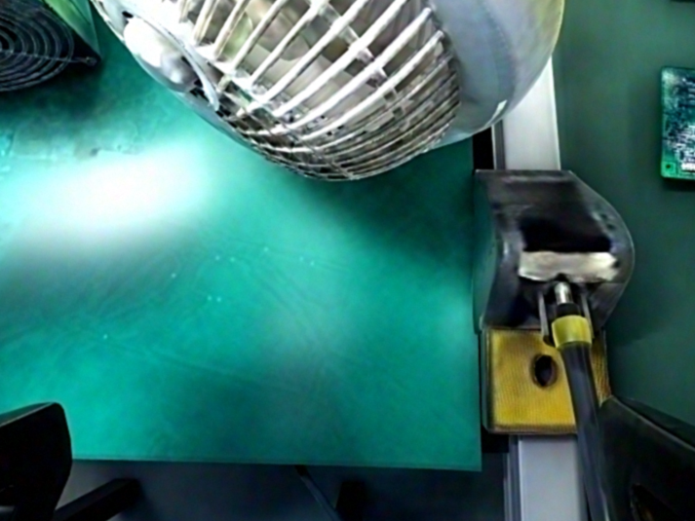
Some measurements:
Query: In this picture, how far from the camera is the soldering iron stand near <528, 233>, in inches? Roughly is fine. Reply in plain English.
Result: The camera is separated from the soldering iron stand near <528, 233> by 13 in.
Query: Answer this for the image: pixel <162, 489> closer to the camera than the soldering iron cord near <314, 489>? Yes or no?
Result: No
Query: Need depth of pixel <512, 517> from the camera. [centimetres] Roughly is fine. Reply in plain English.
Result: The camera sees pixel <512, 517> at a depth of 40 cm.
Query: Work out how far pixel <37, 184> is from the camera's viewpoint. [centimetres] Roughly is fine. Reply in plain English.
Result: Looking through the camera, pixel <37, 184> is about 43 cm away.
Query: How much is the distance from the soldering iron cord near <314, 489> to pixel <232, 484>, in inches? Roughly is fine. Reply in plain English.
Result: The soldering iron cord near <314, 489> and pixel <232, 484> sit about 30 in from each other.
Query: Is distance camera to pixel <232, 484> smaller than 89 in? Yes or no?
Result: Yes
